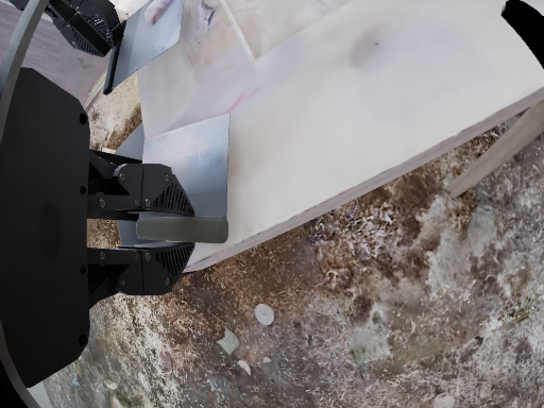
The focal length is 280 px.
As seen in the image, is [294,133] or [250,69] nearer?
[294,133]

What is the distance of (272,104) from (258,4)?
0.426ft

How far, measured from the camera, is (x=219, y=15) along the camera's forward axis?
0.753ft

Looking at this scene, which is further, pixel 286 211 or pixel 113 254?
pixel 286 211

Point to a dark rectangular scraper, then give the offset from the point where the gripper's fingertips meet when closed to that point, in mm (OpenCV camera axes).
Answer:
(139, 33), offset (-84, -221, 52)

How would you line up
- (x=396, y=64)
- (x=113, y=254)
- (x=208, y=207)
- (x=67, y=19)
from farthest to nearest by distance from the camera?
(x=67, y=19) → (x=208, y=207) → (x=396, y=64) → (x=113, y=254)

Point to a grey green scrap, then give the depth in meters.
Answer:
[230,339], 1.066 meters

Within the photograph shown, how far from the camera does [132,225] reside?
0.928 metres

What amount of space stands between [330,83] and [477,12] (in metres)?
0.123

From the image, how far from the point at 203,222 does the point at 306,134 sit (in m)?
0.095

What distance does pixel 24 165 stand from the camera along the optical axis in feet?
0.158

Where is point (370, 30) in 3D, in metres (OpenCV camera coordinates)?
(0.068, -0.120, 0.157)

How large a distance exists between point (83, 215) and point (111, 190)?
0.054 meters

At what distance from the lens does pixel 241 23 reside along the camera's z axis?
23.1cm

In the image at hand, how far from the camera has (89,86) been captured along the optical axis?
1525 millimetres

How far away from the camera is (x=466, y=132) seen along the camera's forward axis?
0.433ft

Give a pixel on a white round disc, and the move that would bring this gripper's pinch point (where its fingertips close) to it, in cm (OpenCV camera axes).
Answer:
[262,311], offset (3.8, 38.7, 78.5)

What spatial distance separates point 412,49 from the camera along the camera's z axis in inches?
5.62

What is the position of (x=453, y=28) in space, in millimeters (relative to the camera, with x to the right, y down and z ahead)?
(119, -115, 128)

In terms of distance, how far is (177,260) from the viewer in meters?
0.173
